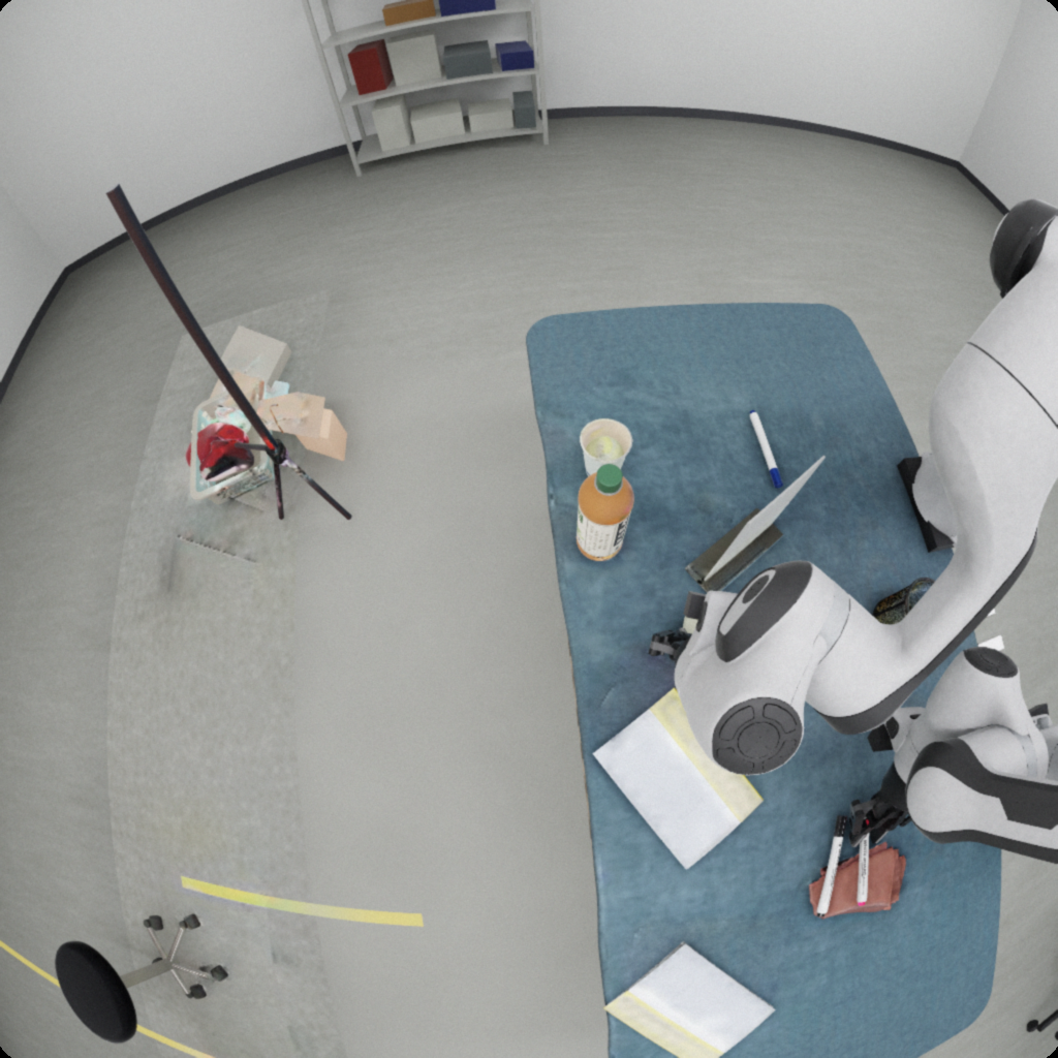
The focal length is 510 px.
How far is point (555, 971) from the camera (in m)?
1.040
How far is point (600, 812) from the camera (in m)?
0.593
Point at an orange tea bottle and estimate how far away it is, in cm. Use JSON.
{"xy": [597, 518], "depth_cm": 59.1}
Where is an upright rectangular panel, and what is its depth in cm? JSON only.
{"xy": [726, 564], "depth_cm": 71.0}
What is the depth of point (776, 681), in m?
0.328
